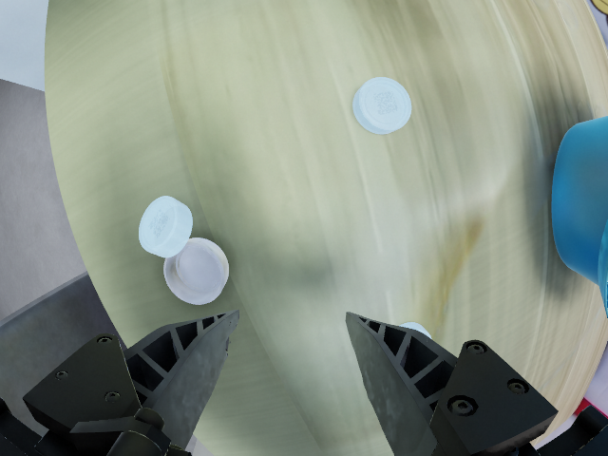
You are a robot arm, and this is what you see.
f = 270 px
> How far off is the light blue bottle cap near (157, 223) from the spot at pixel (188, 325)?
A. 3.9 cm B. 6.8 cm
B
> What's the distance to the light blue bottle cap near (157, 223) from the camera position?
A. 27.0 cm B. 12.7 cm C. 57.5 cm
B
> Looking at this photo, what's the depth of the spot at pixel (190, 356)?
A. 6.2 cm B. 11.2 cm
A
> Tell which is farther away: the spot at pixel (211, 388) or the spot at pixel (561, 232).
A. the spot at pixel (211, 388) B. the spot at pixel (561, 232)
B
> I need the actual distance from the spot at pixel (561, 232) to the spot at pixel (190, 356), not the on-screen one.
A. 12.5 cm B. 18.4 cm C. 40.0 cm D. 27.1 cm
D
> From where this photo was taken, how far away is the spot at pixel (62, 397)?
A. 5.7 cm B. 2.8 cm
B
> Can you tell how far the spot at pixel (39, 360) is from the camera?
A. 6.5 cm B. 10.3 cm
B
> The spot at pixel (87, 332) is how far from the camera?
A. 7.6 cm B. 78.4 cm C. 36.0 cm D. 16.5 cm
D
